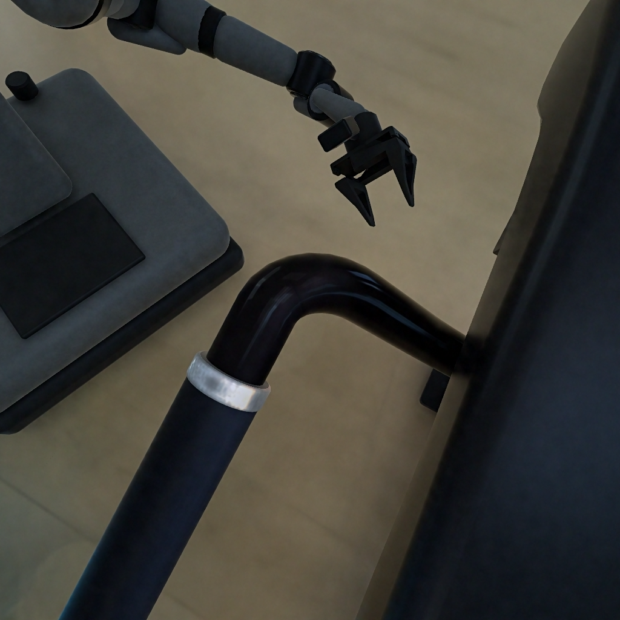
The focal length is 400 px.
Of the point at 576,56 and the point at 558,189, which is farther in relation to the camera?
the point at 576,56

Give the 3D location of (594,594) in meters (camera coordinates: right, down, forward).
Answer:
(0.100, 0.100, 0.141)

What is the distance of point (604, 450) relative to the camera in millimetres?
142

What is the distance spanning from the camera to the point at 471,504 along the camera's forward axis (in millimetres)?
148

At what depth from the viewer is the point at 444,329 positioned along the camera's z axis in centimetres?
21.1

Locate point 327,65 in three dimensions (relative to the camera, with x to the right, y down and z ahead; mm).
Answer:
(26, -363, 596)

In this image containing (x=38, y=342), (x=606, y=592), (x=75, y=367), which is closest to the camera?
(x=606, y=592)

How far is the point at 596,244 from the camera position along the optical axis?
14.7 centimetres

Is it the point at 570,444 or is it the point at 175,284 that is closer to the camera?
the point at 570,444

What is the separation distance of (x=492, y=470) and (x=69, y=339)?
59.5 cm

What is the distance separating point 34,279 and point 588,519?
0.67m

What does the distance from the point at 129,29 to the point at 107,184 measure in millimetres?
223

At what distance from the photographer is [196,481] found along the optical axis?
5.86 inches

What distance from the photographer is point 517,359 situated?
149mm

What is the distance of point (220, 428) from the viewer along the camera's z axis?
5.82 inches

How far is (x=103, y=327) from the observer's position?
1.970 ft

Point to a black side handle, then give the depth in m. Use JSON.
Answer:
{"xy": [165, 516], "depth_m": 0.147}

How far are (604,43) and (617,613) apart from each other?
0.21m
